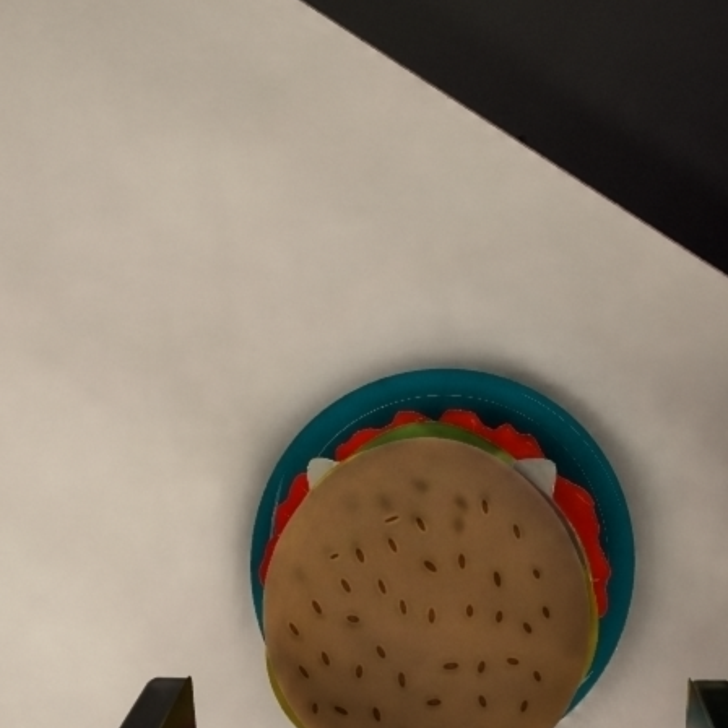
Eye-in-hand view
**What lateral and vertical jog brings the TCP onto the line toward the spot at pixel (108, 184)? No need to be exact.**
4 inches left, 3 inches up

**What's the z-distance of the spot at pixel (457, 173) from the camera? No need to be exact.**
9 inches

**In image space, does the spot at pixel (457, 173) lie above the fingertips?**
yes

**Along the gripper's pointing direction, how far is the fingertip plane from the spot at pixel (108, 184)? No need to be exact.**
4 inches

